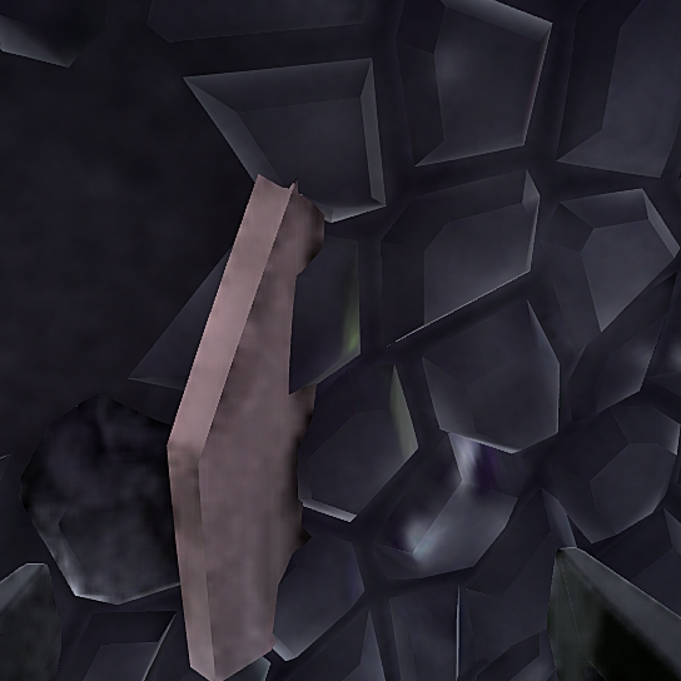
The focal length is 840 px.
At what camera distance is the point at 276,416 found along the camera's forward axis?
0.164 m

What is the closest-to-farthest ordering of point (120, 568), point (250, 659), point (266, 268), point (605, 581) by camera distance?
point (605, 581) → point (266, 268) → point (120, 568) → point (250, 659)

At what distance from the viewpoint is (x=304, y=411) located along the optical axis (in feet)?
0.572

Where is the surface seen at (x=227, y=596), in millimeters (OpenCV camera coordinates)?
(-23, 53, 173)

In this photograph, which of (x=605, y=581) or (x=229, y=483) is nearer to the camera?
(x=605, y=581)

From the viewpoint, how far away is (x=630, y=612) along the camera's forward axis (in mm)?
90

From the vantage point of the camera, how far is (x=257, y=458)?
16.4cm

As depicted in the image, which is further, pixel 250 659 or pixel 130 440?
pixel 250 659

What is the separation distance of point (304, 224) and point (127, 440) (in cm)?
5.3

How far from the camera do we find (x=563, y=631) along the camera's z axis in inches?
4.31

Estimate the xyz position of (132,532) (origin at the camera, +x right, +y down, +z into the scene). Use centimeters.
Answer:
(-4.1, 3.8, 16.5)

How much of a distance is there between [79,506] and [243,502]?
31 mm

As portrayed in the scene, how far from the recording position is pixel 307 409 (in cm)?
17.6

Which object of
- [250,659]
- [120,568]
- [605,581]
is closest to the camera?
[605,581]

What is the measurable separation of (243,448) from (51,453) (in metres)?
0.036

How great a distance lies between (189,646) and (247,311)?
0.083 metres

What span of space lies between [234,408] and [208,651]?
62 mm

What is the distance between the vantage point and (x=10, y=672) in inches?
3.74

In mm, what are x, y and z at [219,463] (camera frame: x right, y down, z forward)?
(-22, 22, 153)

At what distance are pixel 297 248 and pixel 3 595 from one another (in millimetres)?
75

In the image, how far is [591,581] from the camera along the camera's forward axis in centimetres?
9.9

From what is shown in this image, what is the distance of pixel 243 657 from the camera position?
19.0 centimetres

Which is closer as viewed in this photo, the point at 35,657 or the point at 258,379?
the point at 35,657
